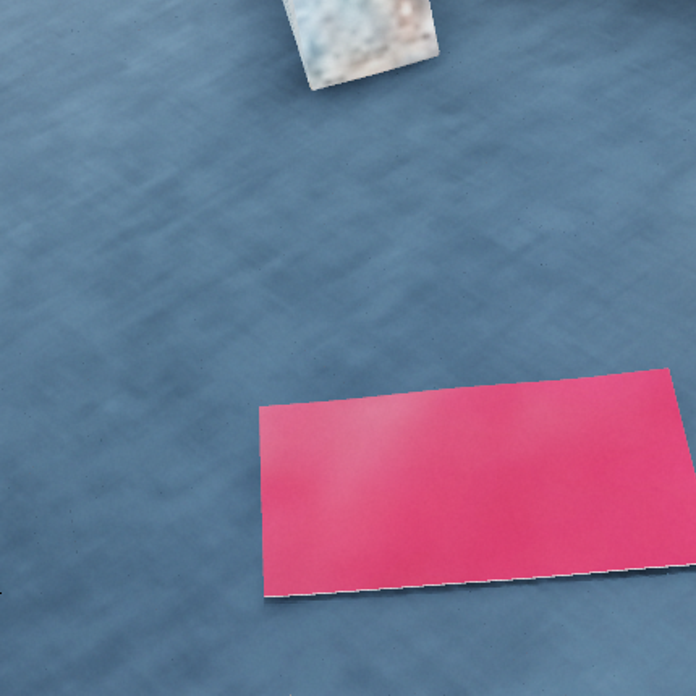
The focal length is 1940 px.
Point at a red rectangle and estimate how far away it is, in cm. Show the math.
Pixel: (496, 466)
Edges: (262, 501), (692, 465)
Size in pixels = sqrt((692 - 262)^2 + (501 - 465)^2) = 432 px
Actual size: about 7.2 cm
Distance from the camera = focal length * actual size / size in pixels = 1940 * 7.2 / 432 = 32.3 cm
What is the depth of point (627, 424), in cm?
32.6
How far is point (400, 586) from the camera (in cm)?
30.6
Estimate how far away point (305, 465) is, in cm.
33.0
